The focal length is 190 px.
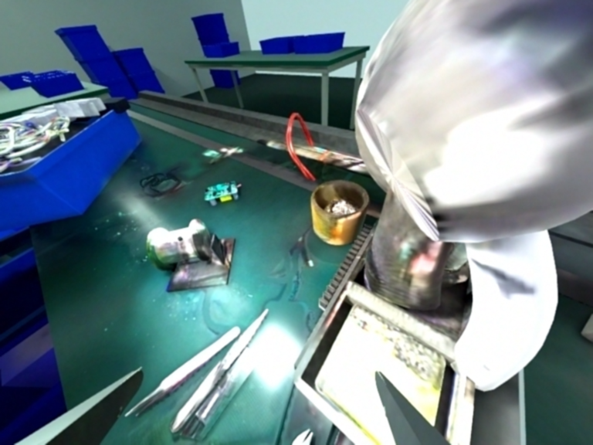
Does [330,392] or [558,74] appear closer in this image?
[558,74]

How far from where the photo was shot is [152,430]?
169 mm

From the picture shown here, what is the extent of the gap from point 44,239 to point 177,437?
0.449 metres

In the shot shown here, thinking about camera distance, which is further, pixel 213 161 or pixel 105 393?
pixel 213 161

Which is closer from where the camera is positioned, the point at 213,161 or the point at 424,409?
the point at 424,409

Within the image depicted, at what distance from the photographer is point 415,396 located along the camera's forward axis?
0.095m

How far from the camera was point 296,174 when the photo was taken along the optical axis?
1.379 feet

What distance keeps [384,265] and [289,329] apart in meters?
0.151

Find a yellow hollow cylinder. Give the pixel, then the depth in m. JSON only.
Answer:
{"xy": [343, 212], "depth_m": 0.273}

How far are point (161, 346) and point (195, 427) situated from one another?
0.090 metres

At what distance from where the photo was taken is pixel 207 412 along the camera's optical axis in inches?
6.77

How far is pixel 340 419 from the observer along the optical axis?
90 millimetres

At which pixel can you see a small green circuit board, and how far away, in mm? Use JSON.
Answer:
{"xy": [224, 195], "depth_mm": 361}

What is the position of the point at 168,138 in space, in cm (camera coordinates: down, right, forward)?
(-28.7, -43.8, 64.5)

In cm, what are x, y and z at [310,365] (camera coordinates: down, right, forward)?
(8.7, 0.9, 11.5)

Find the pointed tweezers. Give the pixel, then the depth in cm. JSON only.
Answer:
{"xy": [207, 385], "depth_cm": 18.4}

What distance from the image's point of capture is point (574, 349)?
17.9 cm

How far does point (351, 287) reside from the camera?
0.437 feet

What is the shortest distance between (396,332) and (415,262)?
0.158ft

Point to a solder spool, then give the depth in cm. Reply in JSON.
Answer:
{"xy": [202, 255], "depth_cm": 25.1}

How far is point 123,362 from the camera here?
0.207 meters
